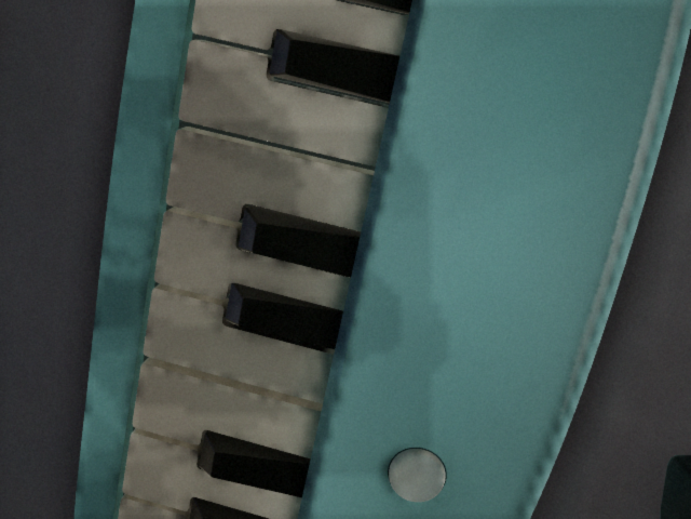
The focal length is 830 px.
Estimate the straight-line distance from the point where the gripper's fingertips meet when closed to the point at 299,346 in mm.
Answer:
47

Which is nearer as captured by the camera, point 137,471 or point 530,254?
point 530,254

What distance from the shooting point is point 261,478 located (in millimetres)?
155

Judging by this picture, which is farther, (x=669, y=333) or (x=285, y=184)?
(x=669, y=333)

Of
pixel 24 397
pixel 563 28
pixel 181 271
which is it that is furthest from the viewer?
pixel 24 397

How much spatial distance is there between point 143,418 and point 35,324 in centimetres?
4.1

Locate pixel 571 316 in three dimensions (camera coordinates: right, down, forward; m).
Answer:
(0.038, 0.009, 0.138)

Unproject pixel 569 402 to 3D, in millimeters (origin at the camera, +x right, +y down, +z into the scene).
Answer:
(38, 25, 143)

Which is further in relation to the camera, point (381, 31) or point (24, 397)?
point (24, 397)

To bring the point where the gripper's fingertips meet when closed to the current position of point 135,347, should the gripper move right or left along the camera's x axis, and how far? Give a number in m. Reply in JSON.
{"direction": "left", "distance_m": 0.037}

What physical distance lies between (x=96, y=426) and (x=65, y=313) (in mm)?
29

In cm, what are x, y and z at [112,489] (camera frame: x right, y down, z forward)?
(-4.7, 4.6, 16.6)

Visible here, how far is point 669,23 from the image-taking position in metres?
0.12

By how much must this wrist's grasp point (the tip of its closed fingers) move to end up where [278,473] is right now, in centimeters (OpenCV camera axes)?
(-1.0, 1.0, 5.0)

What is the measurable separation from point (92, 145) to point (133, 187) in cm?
2.6

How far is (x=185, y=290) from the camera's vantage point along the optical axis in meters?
0.15

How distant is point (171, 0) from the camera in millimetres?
140

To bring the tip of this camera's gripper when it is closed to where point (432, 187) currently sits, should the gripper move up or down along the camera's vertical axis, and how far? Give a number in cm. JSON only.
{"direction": "up", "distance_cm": 4.1}

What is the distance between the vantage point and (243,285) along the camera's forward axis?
0.15 m

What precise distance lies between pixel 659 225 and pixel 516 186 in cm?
4.0

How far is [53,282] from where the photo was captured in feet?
0.58

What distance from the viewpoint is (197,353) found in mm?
153

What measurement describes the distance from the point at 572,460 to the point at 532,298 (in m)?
0.05

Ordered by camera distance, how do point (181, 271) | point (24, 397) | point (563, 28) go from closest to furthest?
point (563, 28)
point (181, 271)
point (24, 397)

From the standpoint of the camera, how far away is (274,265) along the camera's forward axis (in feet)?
0.48

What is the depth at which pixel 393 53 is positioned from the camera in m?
0.13
